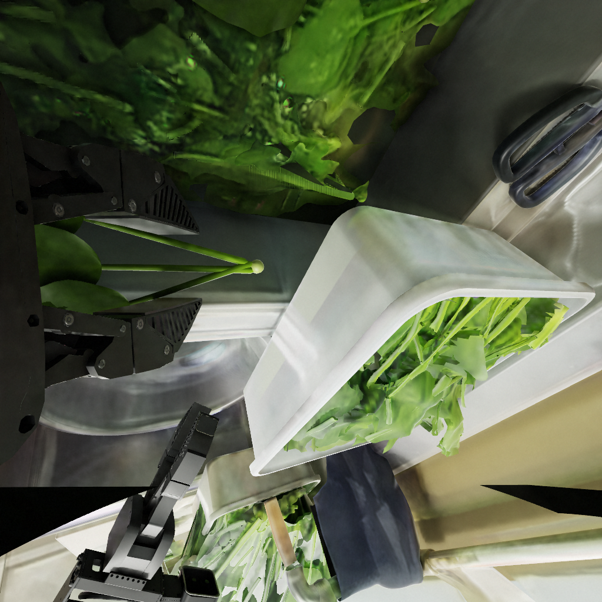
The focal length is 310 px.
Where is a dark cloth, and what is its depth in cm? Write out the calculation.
Location: (373, 522)
Edge pixels: (318, 535), (410, 509)
Span in the image = √((410 - 318)² + (535 - 509)²) = 96 px
Physical span ≈ 13.4 cm
Depth = focal length · physical span / span in the image = 310 · 13.4 / 96 = 43.3 cm
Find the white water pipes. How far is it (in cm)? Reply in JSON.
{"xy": [579, 549], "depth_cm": 26.7}
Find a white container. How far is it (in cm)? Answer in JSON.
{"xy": [354, 274], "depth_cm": 18.9}
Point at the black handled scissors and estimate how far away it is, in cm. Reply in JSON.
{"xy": [542, 163], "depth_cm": 23.8}
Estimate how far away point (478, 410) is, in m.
0.354
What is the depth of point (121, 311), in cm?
14.0
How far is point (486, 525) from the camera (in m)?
0.374
